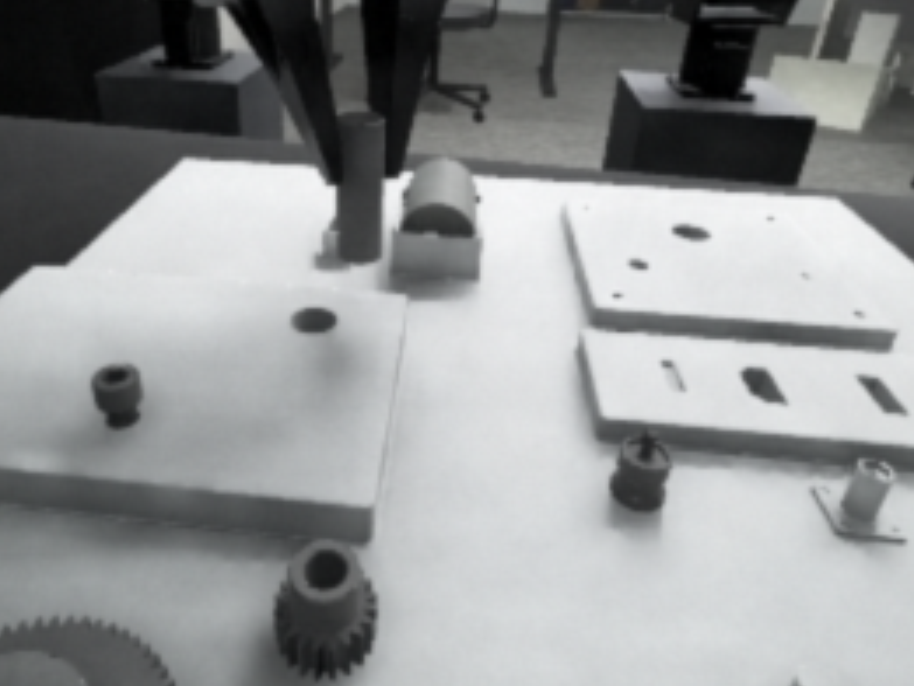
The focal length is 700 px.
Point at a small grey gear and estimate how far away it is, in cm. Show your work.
Position in the image: (313, 617)
Edge pixels: (273, 612), (377, 612)
Size in pixels = 377 - 273 = 104 px
Actual size ~ 2.3 cm
Distance from the camera = focal length * actual size / size in pixels = 700 * 2.3 / 104 = 15.5 cm
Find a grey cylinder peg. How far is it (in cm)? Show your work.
Position in the image: (362, 211)
Edge pixels: (360, 112), (360, 266)
Size in pixels = 266 - 112 = 154 px
Actual size ~ 5.1 cm
Distance from the camera = focal length * actual size / size in pixels = 700 * 5.1 / 154 = 23.2 cm
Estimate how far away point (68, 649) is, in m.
0.14
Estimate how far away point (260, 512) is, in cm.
17.8
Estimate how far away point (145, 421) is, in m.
0.20
